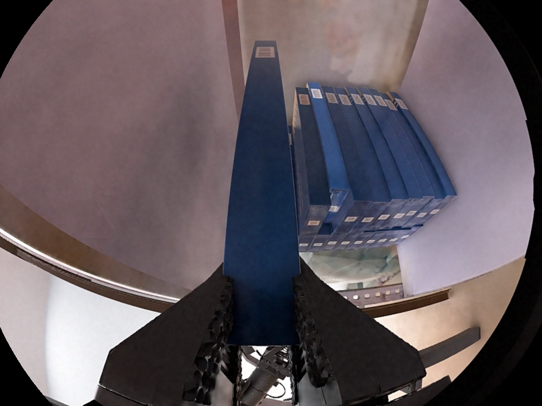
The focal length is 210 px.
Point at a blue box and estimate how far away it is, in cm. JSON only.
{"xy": [268, 215], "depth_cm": 7.7}
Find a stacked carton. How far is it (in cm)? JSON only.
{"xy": [375, 112], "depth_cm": 31.3}
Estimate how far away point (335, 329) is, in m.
0.038
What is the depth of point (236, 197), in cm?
8.1
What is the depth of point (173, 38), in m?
0.125
